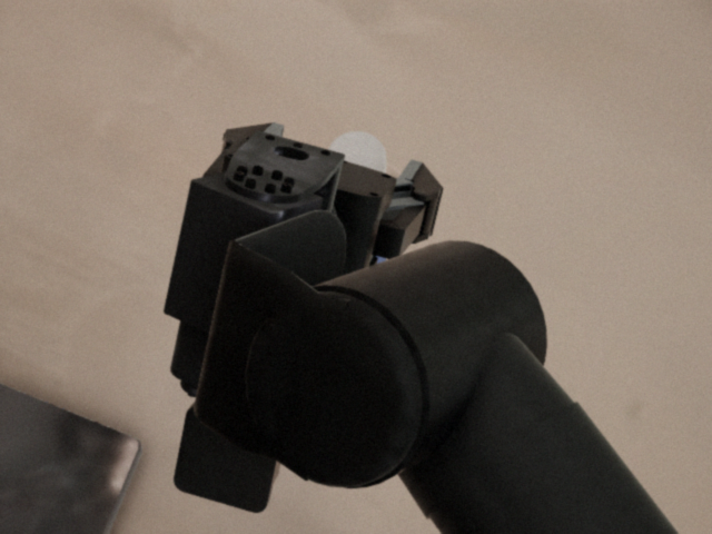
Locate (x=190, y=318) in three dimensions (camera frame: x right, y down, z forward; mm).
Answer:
(-69, 22, 852)

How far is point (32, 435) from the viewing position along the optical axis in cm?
122.0

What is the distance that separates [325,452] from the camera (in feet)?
2.506

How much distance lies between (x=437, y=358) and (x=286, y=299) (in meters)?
0.061

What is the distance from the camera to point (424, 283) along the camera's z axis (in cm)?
78.5

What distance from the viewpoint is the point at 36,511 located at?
1199 mm

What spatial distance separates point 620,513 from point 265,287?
6.30 inches

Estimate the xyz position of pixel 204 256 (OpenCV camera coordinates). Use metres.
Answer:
(-0.063, -0.004, 0.842)

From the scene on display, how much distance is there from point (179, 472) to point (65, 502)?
268 mm

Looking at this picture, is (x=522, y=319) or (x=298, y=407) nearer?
(x=298, y=407)

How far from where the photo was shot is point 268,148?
2.937 ft

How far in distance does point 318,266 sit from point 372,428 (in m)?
0.112

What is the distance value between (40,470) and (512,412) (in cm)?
49.9

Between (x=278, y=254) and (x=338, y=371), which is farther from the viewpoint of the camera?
(x=278, y=254)

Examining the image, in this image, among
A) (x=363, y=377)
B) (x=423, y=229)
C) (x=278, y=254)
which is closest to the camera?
(x=363, y=377)

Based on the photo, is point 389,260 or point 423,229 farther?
point 423,229

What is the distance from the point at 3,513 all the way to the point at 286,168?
41.5 cm

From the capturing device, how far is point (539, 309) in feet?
2.733

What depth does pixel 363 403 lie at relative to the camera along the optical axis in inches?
29.58

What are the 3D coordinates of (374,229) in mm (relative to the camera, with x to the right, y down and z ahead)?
(9, -17, 946)

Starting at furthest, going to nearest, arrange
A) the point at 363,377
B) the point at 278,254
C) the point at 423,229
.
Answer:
the point at 423,229, the point at 278,254, the point at 363,377

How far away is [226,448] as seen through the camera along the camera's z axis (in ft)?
3.092

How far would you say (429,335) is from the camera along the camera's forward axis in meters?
0.759
